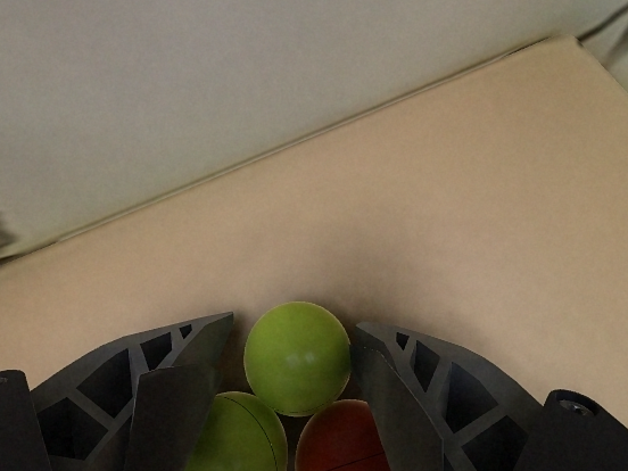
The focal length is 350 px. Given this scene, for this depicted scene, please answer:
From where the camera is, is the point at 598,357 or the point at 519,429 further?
the point at 598,357

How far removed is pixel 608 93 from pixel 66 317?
0.254 meters

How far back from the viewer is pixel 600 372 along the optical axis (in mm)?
133

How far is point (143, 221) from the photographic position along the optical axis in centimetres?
14.2

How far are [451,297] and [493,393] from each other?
0.232 ft

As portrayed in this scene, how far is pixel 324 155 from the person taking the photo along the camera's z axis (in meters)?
0.154

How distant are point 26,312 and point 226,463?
0.100 metres

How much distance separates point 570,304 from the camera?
13.9 centimetres

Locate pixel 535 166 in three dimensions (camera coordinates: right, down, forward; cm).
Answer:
(9.6, -3.0, 15.6)

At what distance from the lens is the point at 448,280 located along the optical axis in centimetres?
14.0

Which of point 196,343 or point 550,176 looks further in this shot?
point 550,176

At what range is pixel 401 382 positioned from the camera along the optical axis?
69 mm

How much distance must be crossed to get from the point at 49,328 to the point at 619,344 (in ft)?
0.698

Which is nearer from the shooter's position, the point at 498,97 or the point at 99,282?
the point at 99,282

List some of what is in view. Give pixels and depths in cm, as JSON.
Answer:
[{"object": "green ball", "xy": [307, 380], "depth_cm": 9.6}]

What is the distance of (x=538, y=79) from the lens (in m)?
0.170

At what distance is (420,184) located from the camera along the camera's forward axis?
0.497 feet

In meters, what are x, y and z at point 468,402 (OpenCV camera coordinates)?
(0.033, 0.036, 0.077)
